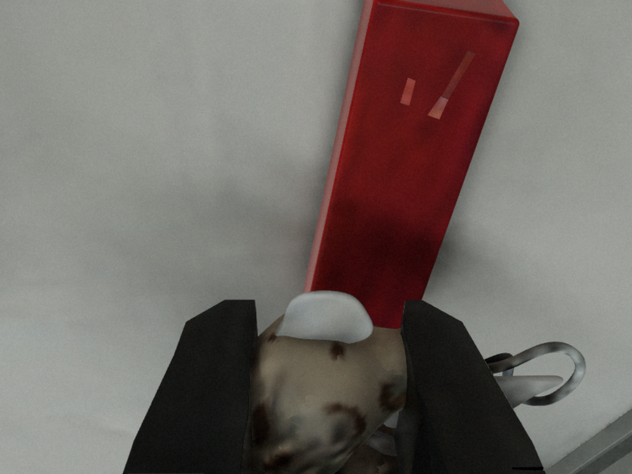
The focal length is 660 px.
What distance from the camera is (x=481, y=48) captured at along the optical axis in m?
0.130

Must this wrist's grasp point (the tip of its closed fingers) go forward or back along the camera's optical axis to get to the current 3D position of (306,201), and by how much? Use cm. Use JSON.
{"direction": "forward", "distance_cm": 4.8}

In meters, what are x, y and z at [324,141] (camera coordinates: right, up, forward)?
(0.002, 0.023, 0.159)

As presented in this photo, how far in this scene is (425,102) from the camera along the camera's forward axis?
13.7 cm

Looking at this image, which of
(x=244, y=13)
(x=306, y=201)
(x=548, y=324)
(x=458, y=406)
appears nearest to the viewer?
(x=458, y=406)

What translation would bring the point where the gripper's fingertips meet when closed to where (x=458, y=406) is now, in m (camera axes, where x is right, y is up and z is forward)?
(0.018, -0.004, -0.026)

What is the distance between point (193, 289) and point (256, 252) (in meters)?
0.023

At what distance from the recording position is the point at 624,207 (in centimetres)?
17.3

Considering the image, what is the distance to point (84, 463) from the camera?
237mm

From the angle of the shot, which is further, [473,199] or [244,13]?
[473,199]

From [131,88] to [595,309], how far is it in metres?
0.144

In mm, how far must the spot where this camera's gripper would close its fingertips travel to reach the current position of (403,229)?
46

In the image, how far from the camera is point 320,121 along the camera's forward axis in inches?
6.13

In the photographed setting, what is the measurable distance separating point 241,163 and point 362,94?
4.0 cm

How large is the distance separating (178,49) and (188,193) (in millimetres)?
38

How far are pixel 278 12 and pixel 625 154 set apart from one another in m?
0.092

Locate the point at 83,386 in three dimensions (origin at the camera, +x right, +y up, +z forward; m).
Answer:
(-0.075, -0.048, 0.211)

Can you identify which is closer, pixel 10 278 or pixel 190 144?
pixel 190 144

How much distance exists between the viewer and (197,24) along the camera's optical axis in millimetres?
141

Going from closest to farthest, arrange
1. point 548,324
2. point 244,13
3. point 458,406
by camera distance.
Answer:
point 458,406 → point 244,13 → point 548,324

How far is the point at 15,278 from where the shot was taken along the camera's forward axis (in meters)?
0.183

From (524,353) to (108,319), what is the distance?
122mm

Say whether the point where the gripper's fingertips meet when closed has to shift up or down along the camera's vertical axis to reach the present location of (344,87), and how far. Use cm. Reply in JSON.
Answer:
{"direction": "up", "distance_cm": 5.5}

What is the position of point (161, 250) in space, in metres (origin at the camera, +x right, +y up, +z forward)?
(-0.042, -0.004, 0.178)

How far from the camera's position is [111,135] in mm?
157

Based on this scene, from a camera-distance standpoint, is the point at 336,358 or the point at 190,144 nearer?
the point at 336,358

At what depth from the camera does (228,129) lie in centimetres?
15.7
